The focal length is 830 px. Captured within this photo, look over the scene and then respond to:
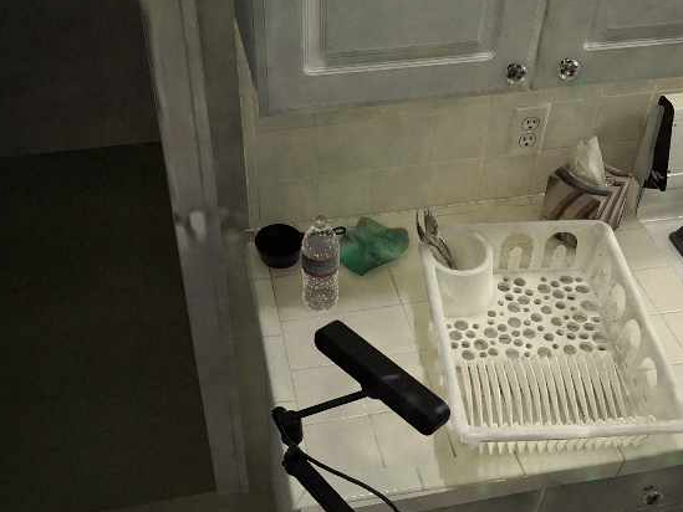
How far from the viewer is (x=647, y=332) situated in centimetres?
128.9

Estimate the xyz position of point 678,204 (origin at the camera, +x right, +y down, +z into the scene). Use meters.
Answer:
(0.683, -0.105, 1.684)

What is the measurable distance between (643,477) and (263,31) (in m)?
0.918

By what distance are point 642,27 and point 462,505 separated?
741mm

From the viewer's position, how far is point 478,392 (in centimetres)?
130.2

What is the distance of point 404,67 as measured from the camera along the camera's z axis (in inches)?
42.59

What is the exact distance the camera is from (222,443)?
206.3 cm

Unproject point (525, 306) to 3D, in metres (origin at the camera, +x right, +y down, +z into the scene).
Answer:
(0.323, 0.088, 1.464)

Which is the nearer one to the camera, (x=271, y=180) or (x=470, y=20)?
(x=470, y=20)

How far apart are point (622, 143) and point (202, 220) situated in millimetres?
846

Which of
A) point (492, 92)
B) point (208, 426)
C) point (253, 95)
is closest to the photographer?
point (492, 92)

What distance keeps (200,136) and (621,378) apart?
2.653 feet

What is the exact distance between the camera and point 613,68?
3.780 ft

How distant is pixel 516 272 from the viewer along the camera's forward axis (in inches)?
59.91

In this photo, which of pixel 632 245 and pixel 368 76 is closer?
pixel 368 76

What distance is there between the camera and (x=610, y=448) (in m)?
1.268

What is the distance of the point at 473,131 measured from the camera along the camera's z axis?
156.6cm
